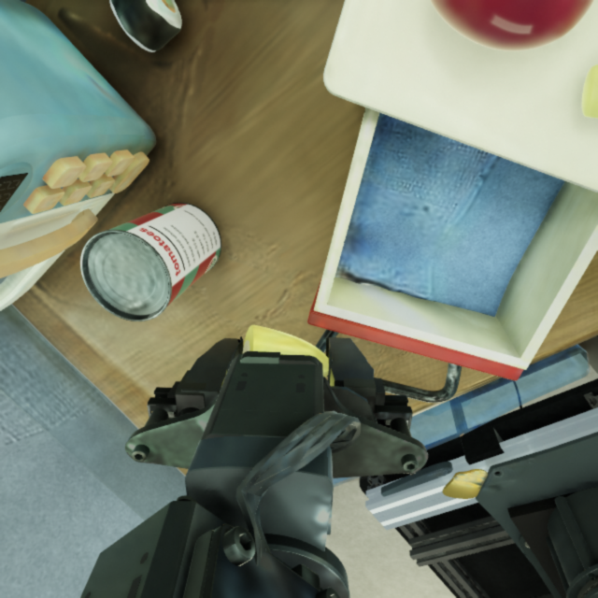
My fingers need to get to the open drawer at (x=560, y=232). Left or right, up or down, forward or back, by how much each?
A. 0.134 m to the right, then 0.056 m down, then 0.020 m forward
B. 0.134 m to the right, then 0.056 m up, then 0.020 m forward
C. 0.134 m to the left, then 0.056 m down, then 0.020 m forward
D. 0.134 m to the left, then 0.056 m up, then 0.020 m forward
B.
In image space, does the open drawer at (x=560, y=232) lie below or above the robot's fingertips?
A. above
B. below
A.
